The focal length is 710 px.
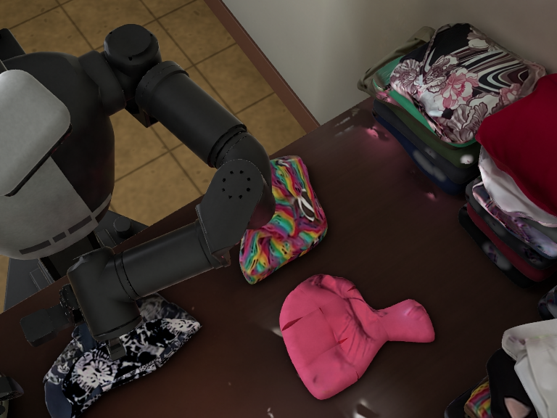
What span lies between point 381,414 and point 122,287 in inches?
23.58

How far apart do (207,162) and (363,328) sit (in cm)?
52.1

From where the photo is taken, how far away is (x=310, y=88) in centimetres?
245.9

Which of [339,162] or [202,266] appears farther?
[339,162]

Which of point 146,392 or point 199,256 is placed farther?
point 146,392

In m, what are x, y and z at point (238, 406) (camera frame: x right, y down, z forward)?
(-0.077, 0.375, 1.358)

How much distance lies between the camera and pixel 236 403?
136.0 cm

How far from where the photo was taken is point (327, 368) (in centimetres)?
137.1

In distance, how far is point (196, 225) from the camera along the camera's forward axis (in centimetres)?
103.9

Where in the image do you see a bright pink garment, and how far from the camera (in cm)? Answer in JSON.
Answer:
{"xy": [318, 346], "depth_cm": 138.3}

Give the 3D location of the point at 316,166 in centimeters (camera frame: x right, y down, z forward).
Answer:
(8.6, -9.6, 161.1)

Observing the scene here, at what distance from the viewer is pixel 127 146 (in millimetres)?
2615

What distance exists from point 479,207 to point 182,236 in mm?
685

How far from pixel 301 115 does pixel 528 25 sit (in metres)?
1.302

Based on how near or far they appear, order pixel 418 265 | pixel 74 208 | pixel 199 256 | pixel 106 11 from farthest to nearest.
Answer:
pixel 106 11
pixel 418 265
pixel 74 208
pixel 199 256

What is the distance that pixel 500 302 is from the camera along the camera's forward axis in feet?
4.814

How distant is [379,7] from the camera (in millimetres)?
1816

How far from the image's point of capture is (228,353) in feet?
4.609
